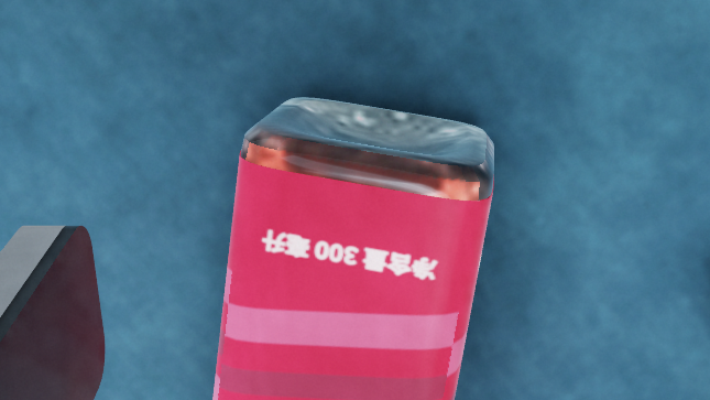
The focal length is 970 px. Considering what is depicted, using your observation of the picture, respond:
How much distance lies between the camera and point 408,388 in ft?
0.702

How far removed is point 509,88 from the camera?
251 mm

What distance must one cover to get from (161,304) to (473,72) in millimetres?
112

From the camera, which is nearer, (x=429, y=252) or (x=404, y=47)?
(x=429, y=252)

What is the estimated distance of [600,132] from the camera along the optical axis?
0.250m

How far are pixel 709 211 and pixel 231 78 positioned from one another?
131mm

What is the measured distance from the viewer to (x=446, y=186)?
201 mm

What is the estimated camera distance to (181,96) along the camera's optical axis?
10.38 inches

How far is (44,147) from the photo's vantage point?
10.75 inches

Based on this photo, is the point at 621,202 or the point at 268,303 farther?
the point at 621,202

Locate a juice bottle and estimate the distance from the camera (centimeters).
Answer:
(362, 249), 20.7 centimeters

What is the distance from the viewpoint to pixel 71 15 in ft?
0.860

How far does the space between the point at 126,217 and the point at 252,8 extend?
70 millimetres

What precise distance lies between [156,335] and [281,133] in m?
0.102

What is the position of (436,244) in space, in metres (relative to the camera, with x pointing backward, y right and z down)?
(-0.204, 0.017, 0.009)

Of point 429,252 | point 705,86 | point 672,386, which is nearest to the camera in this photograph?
point 429,252

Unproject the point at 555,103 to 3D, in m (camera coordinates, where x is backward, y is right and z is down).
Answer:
(-0.250, 0.052, -0.025)

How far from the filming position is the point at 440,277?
207 millimetres
